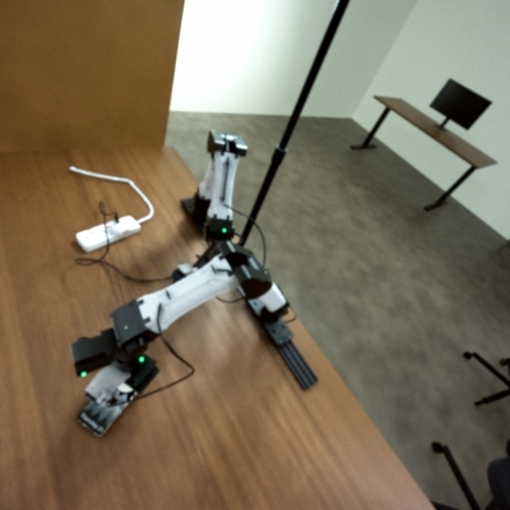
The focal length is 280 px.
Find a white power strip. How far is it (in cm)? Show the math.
Pixel: (97, 237)
Endpoints: (89, 229), (96, 248)
Apparent span = √((96 − 89)² + (248 − 229)²) = 20 px
Physical span ≈ 6.6 cm
Depth = focal length × physical span ÷ apparent span = 280 × 6.6 ÷ 20 = 92.4 cm
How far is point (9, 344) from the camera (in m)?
0.68
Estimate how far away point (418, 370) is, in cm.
197.1
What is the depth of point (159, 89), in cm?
120.3
